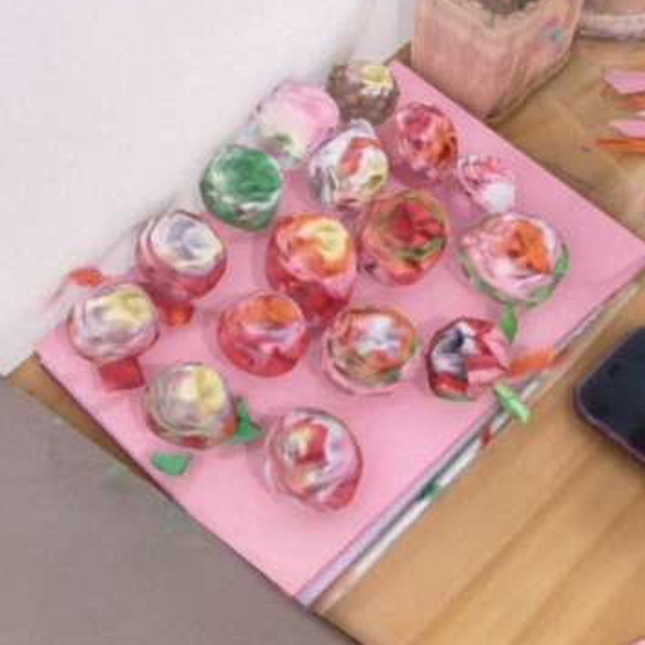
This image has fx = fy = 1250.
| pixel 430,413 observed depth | 69.9 centimetres. |
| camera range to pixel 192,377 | 65.3 centimetres. |
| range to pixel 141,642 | 62.5 centimetres. |
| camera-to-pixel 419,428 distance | 69.5 centimetres. |
